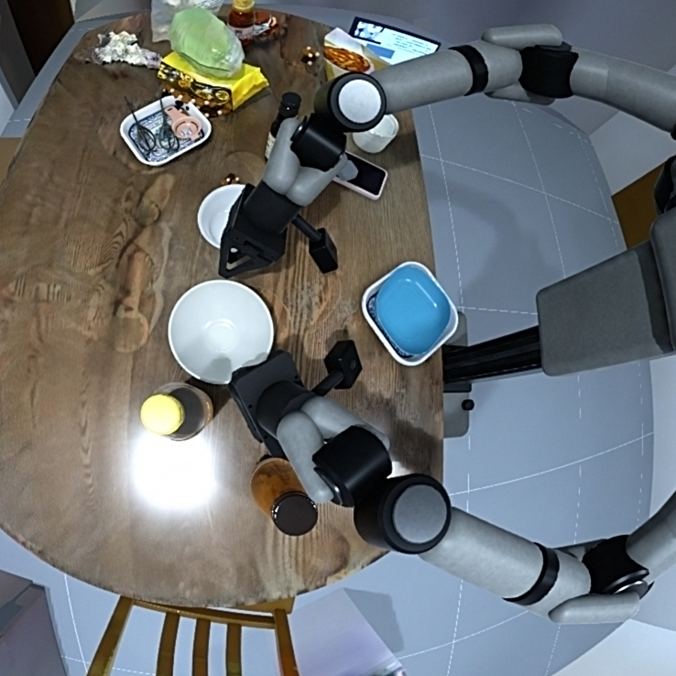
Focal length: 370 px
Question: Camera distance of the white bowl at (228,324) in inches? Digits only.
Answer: 20.8

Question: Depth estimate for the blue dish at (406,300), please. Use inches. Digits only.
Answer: 24.2

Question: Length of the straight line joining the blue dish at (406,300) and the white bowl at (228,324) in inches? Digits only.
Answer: 11.6

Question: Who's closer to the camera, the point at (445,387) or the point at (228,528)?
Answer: point at (228,528)

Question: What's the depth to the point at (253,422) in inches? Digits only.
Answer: 13.9

